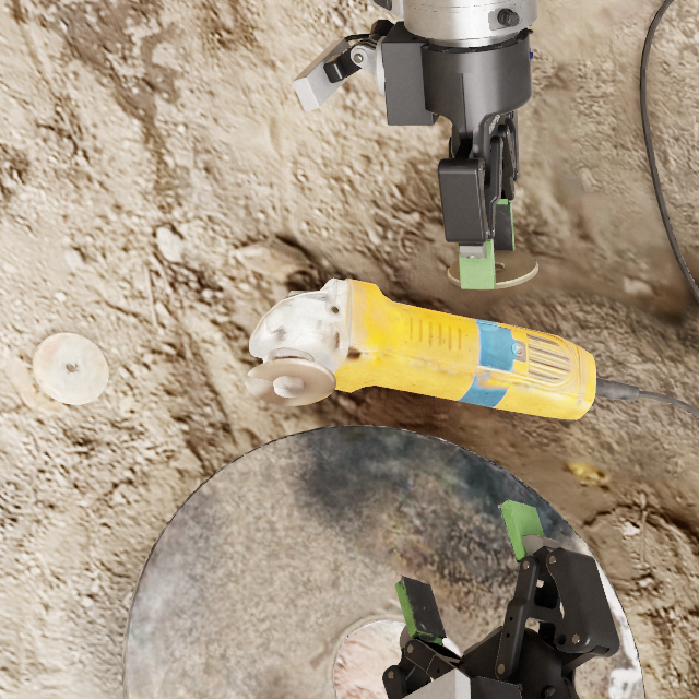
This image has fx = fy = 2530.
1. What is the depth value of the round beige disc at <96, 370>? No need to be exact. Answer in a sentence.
I'd estimate 1.8 m.
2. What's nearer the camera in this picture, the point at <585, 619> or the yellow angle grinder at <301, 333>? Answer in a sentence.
Pretty sure it's the point at <585, 619>.
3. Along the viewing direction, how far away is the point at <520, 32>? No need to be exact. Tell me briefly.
1.7 m.
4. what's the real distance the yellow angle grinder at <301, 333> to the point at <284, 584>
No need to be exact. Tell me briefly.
~0.2 m
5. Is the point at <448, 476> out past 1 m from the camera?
yep
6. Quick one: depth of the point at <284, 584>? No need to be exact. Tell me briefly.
Close to 1.7 m.
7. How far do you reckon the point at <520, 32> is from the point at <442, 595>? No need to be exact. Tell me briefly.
approx 0.4 m
